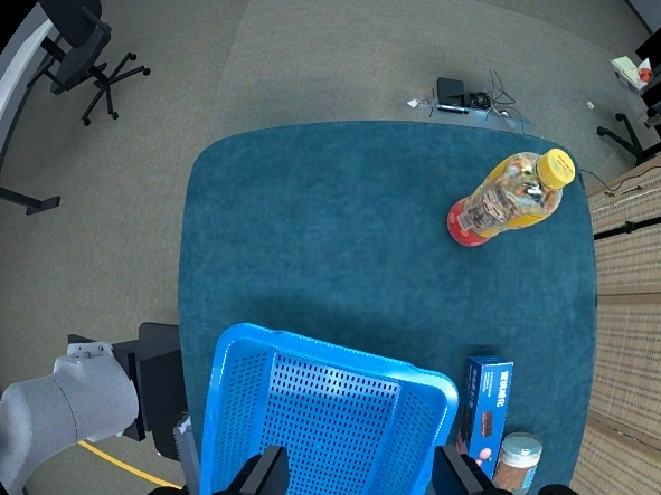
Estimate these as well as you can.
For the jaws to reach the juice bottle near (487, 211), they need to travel 13.1 centimetres right, 15.7 centimetres up and 15.6 centimetres forward.
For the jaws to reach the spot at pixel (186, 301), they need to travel 26.4 centimetres left, 6.0 centimetres up and 28.0 centimetres forward.
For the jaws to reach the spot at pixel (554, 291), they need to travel 31.6 centimetres right, 7.4 centimetres up and 28.4 centimetres forward.
